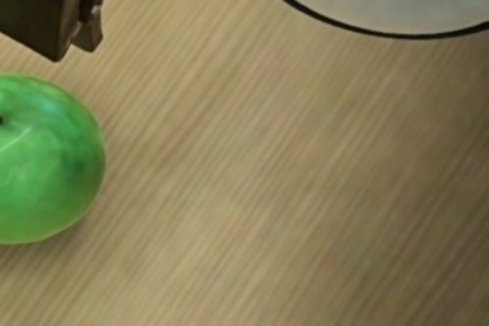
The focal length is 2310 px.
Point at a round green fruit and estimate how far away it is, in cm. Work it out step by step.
Pixel: (38, 157)
Edges: (7, 72), (7, 243)
Size in pixels = 243 - 72 = 171 px
Real size ≈ 7.2 cm
Depth = focal length × real size / size in pixels = 2310 × 7.2 / 171 = 97.3 cm
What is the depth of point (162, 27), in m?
1.06
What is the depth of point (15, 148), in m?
0.95
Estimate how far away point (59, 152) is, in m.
0.96
